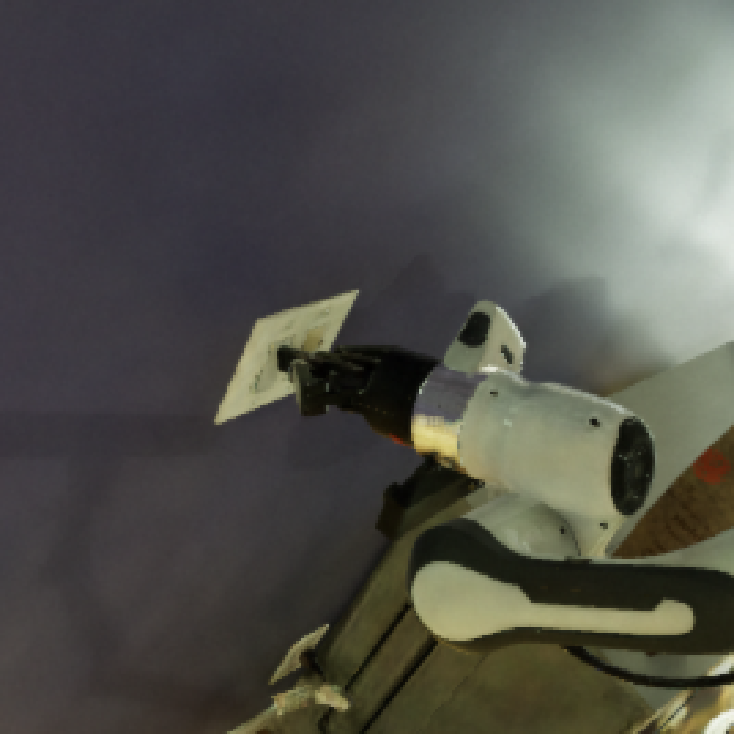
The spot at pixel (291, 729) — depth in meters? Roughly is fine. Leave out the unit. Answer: 2.1
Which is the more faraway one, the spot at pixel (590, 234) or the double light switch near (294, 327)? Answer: spot at pixel (590, 234)
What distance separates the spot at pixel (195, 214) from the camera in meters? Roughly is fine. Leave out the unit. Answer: 0.8
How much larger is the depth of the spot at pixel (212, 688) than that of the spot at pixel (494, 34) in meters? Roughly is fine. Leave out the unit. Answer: 0.8
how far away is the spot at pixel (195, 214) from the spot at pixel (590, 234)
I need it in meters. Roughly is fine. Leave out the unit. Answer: 0.7
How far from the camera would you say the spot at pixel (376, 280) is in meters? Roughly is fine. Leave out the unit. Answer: 1.1
